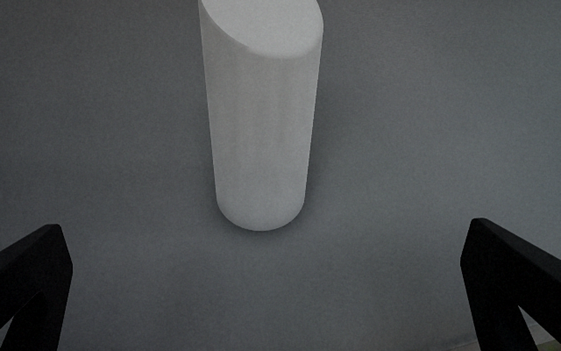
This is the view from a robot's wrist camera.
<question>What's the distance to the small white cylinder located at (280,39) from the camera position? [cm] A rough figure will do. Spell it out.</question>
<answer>fourteen centimetres</answer>
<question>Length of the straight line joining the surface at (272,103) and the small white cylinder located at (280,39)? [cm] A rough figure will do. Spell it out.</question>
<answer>two centimetres</answer>
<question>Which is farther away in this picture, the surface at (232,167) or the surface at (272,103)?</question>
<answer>the surface at (232,167)</answer>
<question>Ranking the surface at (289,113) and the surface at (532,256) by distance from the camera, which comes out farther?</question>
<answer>the surface at (289,113)</answer>
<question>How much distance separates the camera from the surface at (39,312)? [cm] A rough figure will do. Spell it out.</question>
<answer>ten centimetres</answer>
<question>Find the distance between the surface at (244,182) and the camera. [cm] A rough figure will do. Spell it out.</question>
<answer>seventeen centimetres</answer>
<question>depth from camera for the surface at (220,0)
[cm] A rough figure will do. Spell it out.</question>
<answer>thirteen centimetres</answer>
